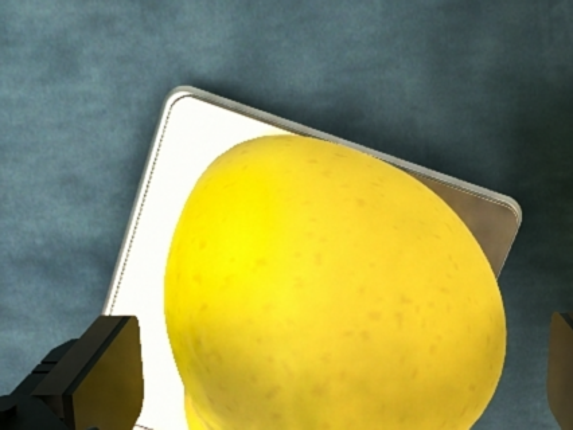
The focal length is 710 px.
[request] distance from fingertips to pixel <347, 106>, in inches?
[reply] about 3.1 inches
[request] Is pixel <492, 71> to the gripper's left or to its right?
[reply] right
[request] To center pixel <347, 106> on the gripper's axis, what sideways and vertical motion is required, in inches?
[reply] right 0.1 inches / up 1.8 inches
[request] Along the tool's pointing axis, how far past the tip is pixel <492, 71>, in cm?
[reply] about 6.4 centimetres
